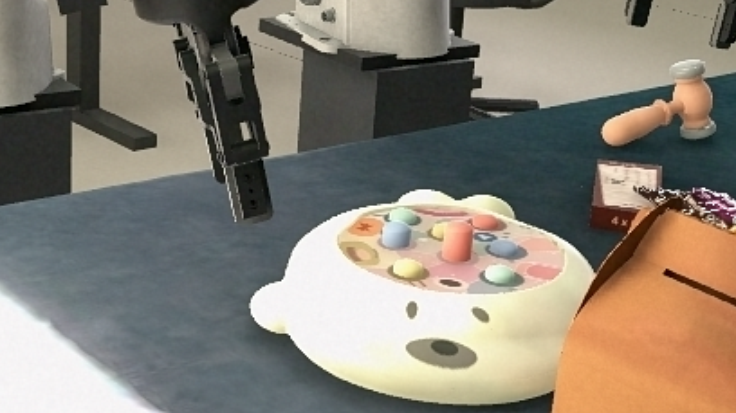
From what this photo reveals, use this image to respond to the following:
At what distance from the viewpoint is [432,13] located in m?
1.494

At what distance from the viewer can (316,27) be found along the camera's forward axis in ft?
5.097

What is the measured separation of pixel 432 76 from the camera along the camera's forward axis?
151.0 cm

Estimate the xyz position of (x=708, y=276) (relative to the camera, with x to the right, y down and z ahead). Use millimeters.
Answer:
(168, 35, 680)

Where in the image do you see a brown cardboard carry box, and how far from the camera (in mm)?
(639, 388), 673 mm

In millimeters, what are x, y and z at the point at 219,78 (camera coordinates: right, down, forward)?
(-78, -67, 704)

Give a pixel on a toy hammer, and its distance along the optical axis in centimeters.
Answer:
[691, 92], 126.9 centimeters

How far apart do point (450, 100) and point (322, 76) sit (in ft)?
0.486

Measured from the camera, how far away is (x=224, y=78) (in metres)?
0.705

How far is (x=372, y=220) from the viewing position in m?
0.882

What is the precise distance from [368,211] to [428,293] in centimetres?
12.9

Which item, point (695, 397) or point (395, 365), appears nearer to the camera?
point (695, 397)

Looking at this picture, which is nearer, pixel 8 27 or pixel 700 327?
pixel 700 327

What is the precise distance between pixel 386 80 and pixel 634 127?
0.324m

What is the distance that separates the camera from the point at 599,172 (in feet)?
3.677

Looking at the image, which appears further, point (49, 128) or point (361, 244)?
point (49, 128)

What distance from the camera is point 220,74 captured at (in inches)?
27.76

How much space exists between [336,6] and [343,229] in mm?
689

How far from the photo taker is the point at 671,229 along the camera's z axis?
69.6 cm
